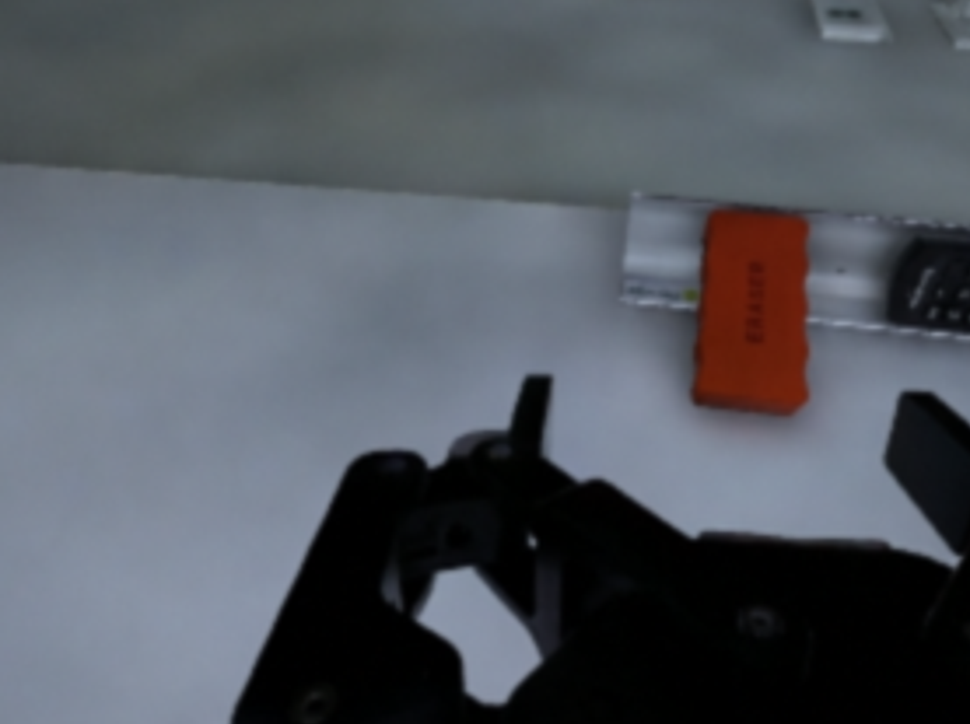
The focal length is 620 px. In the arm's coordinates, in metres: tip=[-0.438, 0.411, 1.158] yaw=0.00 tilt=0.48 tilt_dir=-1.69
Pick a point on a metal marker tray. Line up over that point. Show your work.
Metal marker tray: at (842, 278)
Spot straight below the gripper: above the picture
Gap right in the picture ≈ 0.108 m
Gap up in the picture ≈ -0.120 m
Picture right, in the arm's axes = (cos(yaw), sin(yaw)) = (cos(0.00), sin(0.00)) = (1.000, 0.000)
Picture up, in the arm's axes = (-sin(yaw), cos(yaw)) = (0.000, 1.000)
Move = gap right · picture right + gap up · picture up = 0.108 · (1.000, 0.000) + (-0.120) · (0.000, 1.000) = (0.108, -0.120) m
Goal = tip + move = (-0.438, 0.411) + (0.108, -0.120) = (-0.330, 0.291) m
Length of the move = √(0.108² + (-0.120)²) = 0.161 m
Lined up to begin with (within 0.02 m)? 0.161 ≥ 0.02, so no
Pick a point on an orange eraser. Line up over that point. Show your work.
Orange eraser: at (758, 288)
Spot straight below the gripper: above the picture
Gap right in the picture ≈ 0.046 m
Gap up in the picture ≈ -0.090 m
Picture right, in the arm's axes = (cos(yaw), sin(yaw)) = (cos(0.00), sin(0.00)) = (1.000, 0.000)
Picture up, in the arm's axes = (-sin(yaw), cos(yaw)) = (0.000, 1.000)
Move = gap right · picture right + gap up · picture up = 0.046 · (1.000, 0.000) + (-0.090) · (0.000, 1.000) = (0.046, -0.090) m
Goal = tip + move = (-0.438, 0.411) + (0.046, -0.090) = (-0.392, 0.321) m
Length of the move = √(0.046² + (-0.090)²) = 0.101 m
Lined up to begin with (within 0.02 m)? 0.101 ≥ 0.02, so no
